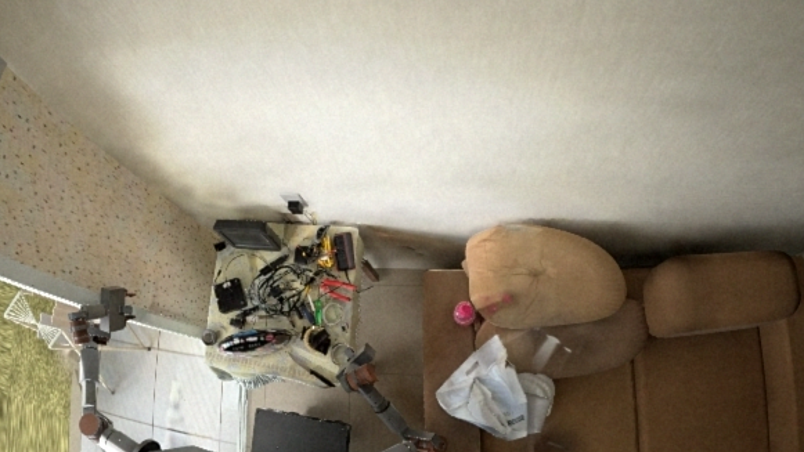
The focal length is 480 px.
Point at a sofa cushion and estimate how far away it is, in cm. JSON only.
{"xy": [561, 268], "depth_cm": 180.2}
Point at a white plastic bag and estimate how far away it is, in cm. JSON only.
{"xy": [478, 398], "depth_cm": 172.5}
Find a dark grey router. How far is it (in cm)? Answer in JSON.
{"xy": [270, 241], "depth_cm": 177.5}
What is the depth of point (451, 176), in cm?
150.3
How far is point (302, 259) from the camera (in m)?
1.840
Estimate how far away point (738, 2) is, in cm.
75.2
